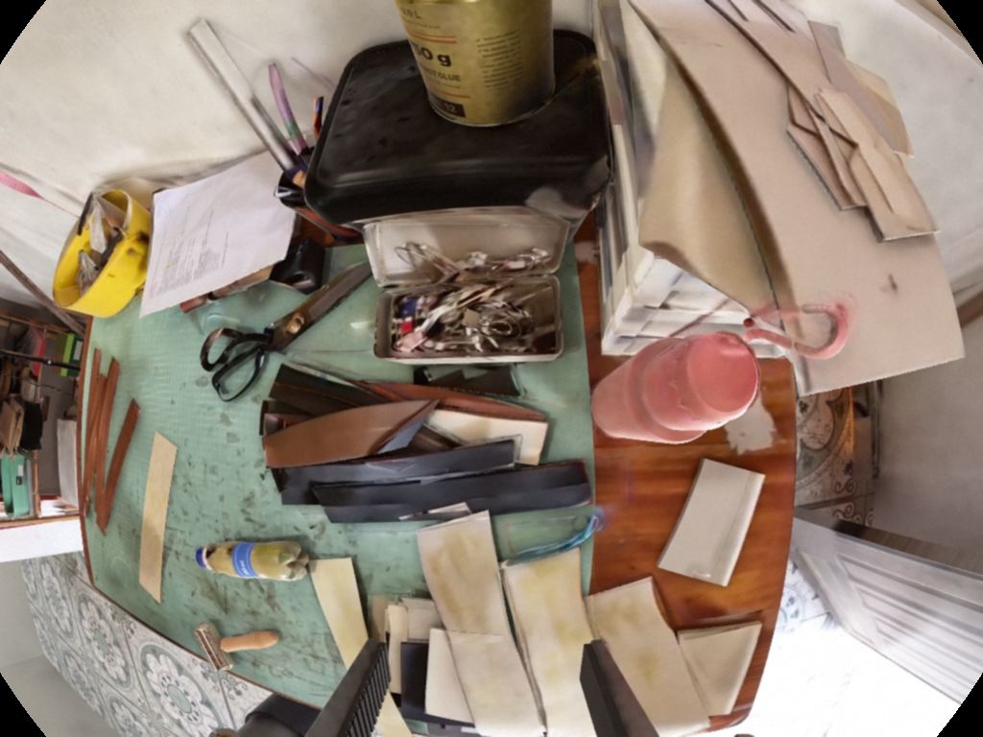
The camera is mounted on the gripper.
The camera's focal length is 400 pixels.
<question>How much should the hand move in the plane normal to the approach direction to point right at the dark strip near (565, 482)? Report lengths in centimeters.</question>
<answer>It's 7.5 centimeters right and 1.3 centimeters up.</answer>
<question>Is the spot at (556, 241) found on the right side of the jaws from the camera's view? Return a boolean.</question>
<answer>True</answer>
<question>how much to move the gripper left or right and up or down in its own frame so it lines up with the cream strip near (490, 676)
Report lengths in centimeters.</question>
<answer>Move the gripper 0.1 centimeters right and 20.0 centimeters down.</answer>
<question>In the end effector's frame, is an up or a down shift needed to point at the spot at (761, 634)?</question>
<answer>In the gripper frame, the vertical direction toward the spot at (761, 634) is down.</answer>
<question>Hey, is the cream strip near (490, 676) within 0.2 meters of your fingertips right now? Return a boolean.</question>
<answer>False</answer>
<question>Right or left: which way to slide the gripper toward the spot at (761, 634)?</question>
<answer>Right, that's it.</answer>
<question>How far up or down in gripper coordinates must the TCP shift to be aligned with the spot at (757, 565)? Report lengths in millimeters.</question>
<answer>The TCP, moving up or down in the tool frame to center on the spot at (757, 565), needs to go 101 millimeters down.</answer>
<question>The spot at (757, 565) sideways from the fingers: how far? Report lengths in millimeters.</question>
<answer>305 millimeters right.</answer>
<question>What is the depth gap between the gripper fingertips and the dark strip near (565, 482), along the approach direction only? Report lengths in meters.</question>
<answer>That'd be 0.237 meters.</answer>
